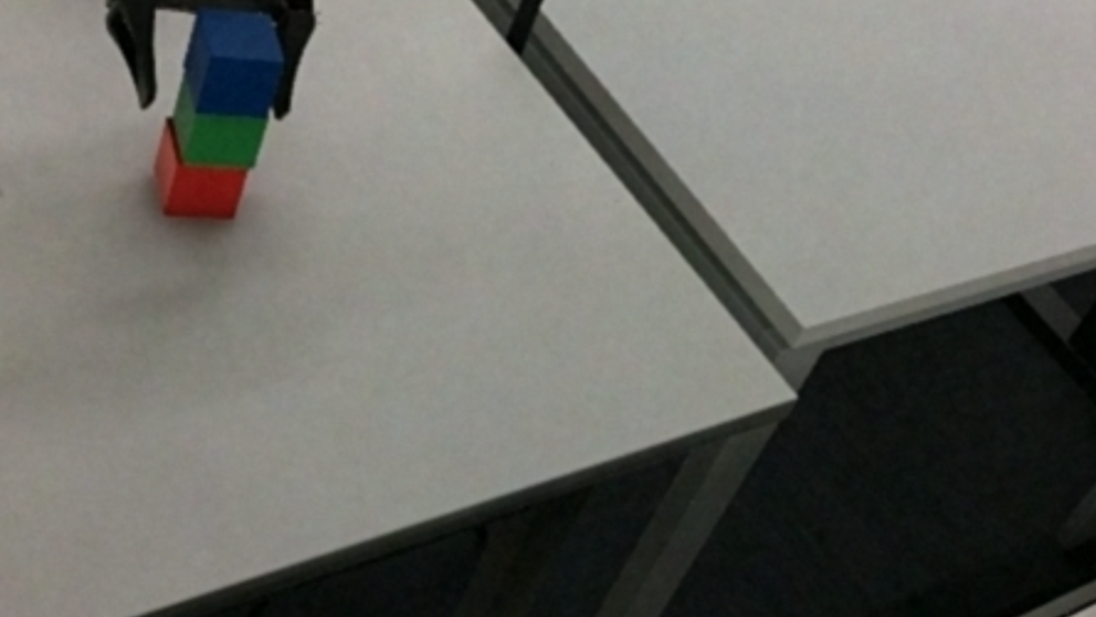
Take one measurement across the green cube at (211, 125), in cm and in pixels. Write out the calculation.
True size ≈ 6.7 cm
Edge pixels: (173, 115), (261, 140)
Size in the image = sqrt((261 - 173)^2 + (140 - 115)^2) = 91 px
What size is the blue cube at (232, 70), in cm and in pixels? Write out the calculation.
True size ≈ 7.0 cm
Edge pixels: (228, 115), (238, 12)
Size in the image = sqrt((238 - 228)^2 + (115 - 12)^2) = 103 px
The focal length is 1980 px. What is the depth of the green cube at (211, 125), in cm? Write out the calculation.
Distance from the camera = focal length * true size / size in the image = 1980 * 6.7 / 91 = 145.8 cm
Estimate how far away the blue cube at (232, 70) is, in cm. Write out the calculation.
Distance from the camera = focal length * true size / size in the image = 1980 * 7.0 / 103 = 134.6 cm
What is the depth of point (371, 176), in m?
1.501
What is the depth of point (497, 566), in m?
1.468
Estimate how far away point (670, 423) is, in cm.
143.7
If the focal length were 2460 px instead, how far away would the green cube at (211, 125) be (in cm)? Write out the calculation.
Distance from the camera = focal length * true size / size in the image = 2460 * 6.7 / 91 = 181.1 cm
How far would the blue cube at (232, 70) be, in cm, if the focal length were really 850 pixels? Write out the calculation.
Distance from the camera = focal length * true size / size in the image = 850 * 7.0 / 103 = 57.8 cm
